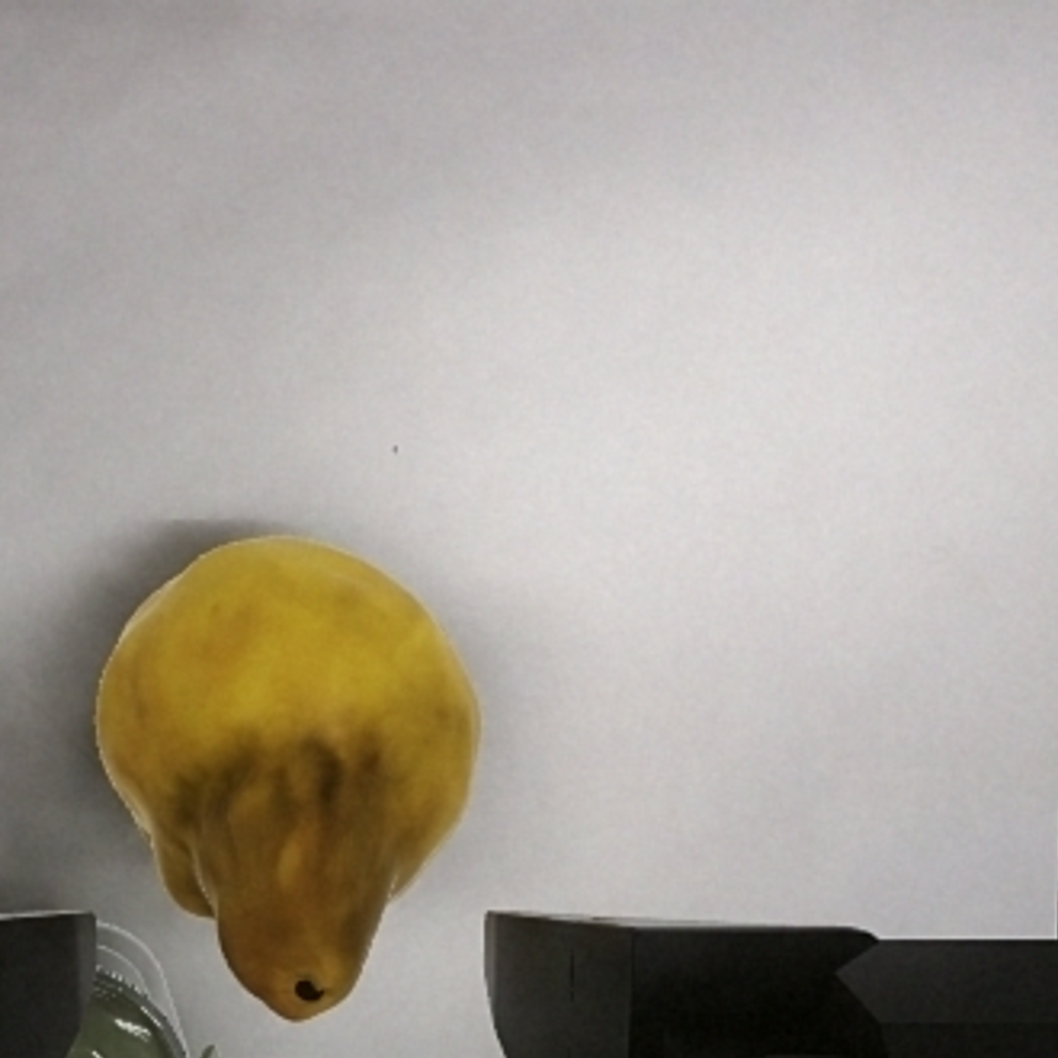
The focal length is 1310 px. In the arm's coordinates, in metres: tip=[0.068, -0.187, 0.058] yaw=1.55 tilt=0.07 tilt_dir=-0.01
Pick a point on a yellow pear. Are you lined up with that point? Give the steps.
Yellow pear: at (299, 668)
Where the gripper would land: (303, 774)
Gap right in the image ≈ 0.001 m
Gap up in the image ≈ 0.039 m
Image right, in the arm's axes = (cos(yaw), sin(yaw)) = (cos(1.55), sin(1.55)) = (0.021, 1.000)
Image up, in the arm's axes = (-sin(yaw), cos(yaw)) = (-1.000, 0.021)
Move = gap right × image right + gap up × image up = 0.001 × (0.021, 1.000) + 0.039 × (-1.000, 0.021) = (-0.039, 0.002) m
Goal = tip + move = (0.068, -0.187) + (-0.039, 0.002) = (0.029, -0.185) m
Distance to move = √((-0.039)² + 0.002²) = 0.039 m
Lined up (within 0.02 m)? 0.039 ≥ 0.02, so no
